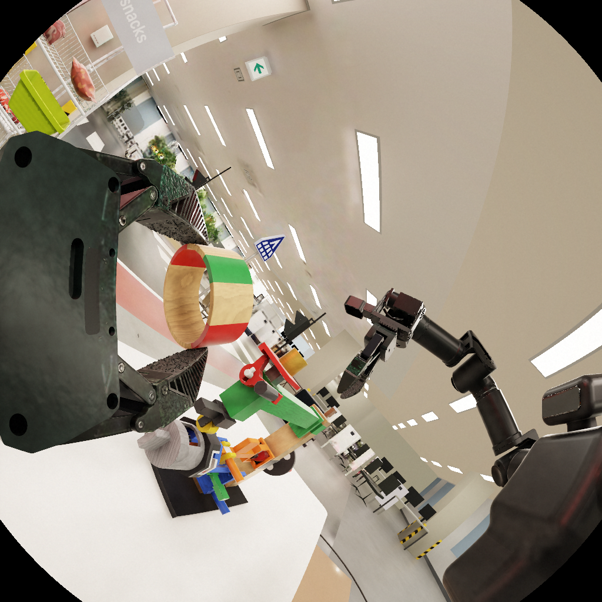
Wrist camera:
Query: At what distance from the camera does the ring near (221, 331) appear? Roughly is fine.
Result: 16 centimetres
Query: Next: the reddish snack bag near (92, 98) or the red plate yellow knob near (277, 375), which is closer to the camera?
Result: the red plate yellow knob
Query: Depth reading at the orange lever near (241, 451)? Roughly is fine.
Result: 34 centimetres
